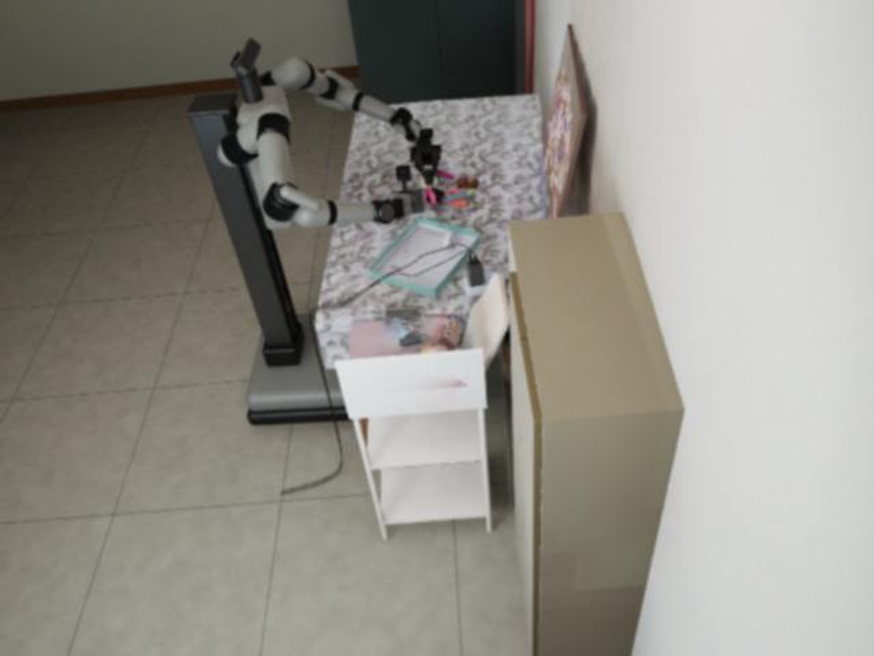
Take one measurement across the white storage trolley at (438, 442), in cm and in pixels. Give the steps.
Physical span ≈ 35.8 cm
Edge pixels: (360, 448), (485, 439)
Span in the image = √((485 - 360)² + (448 - 439)²) = 125 px
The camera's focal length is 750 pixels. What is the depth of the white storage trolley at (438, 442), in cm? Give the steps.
Depth = focal length · physical span / span in the image = 750 · 35.8 / 125 = 214.8 cm
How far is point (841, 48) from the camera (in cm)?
66.0
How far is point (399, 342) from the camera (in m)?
2.090
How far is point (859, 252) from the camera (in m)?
0.650
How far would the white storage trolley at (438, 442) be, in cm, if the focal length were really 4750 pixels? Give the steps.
Depth = focal length · physical span / span in the image = 4750 · 35.8 / 125 = 1360.4 cm
